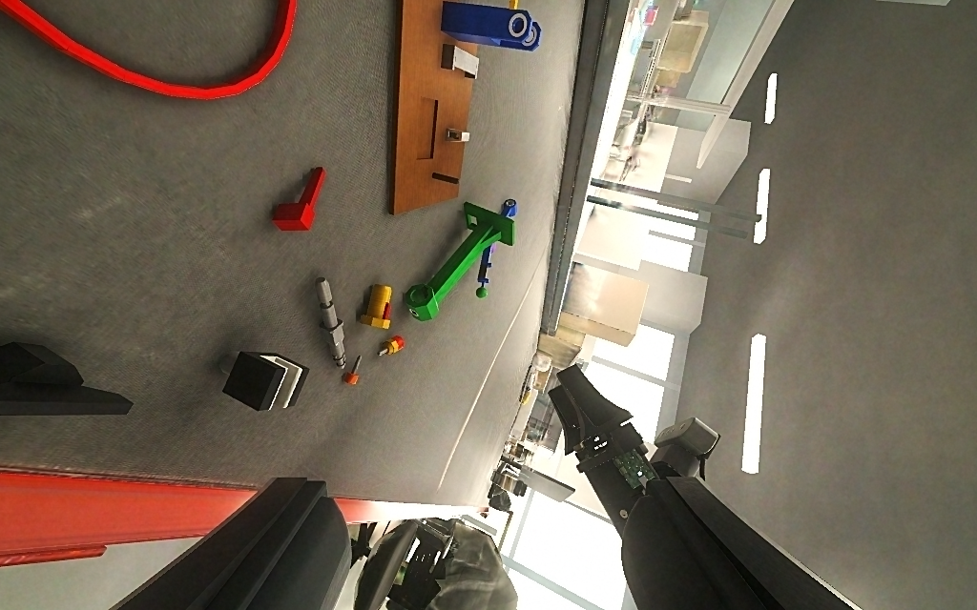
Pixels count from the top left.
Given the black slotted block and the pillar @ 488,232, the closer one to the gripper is the black slotted block.
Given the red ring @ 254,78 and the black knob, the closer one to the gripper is the black knob.
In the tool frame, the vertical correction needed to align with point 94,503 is 0.076 metres down.
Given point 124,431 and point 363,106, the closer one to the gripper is point 124,431.
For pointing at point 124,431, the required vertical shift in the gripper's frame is down.
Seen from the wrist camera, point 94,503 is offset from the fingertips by 0.204 metres left.
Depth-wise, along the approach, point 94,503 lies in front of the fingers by 0.096 metres.
